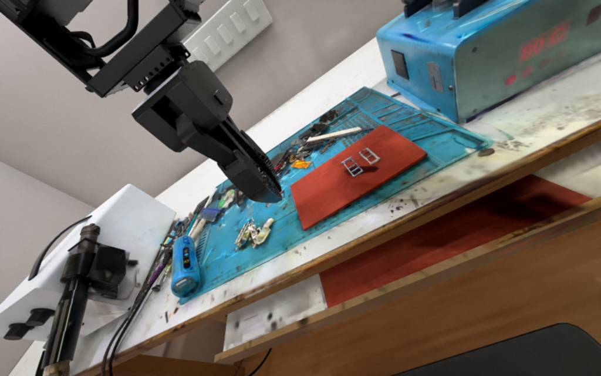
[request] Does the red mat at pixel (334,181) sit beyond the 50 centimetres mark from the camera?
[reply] No
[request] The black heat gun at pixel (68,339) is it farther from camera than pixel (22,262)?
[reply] No
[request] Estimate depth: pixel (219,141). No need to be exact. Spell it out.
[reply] Twenty centimetres
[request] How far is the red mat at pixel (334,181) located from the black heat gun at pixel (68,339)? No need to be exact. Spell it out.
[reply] Forty centimetres
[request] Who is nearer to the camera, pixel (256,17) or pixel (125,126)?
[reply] Pixel (256,17)
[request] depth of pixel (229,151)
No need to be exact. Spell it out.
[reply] Nineteen centimetres
